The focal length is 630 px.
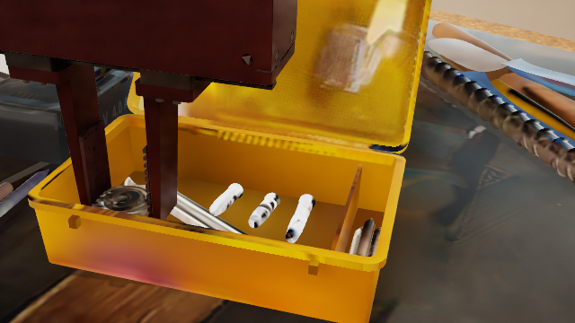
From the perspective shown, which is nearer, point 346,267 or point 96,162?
point 346,267

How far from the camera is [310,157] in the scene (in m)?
0.37

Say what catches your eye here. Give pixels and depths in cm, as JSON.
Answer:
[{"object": "shiny white cylinder", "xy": [307, 201], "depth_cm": 36.4}, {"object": "ribbed steel bar", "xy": [471, 93], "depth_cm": 50.0}]

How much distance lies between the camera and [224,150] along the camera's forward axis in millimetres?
381

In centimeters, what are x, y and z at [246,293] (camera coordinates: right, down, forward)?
(-1.9, 6.3, 29.9)

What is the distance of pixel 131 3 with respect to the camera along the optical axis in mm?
252

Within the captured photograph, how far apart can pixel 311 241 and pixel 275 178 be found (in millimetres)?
54

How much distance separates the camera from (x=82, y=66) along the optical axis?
0.30 meters

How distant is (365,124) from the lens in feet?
1.23

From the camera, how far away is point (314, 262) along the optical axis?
0.896ft

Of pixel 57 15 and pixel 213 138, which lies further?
pixel 213 138

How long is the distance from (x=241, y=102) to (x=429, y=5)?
0.13m

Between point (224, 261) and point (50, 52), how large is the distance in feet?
0.40

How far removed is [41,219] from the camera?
1.013 ft

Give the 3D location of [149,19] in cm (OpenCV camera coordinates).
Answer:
(-5.6, -5.7, 25.3)

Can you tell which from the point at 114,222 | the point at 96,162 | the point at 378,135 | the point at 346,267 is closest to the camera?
the point at 346,267

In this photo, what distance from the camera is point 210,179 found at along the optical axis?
0.39m

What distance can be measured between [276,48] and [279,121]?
13.2cm
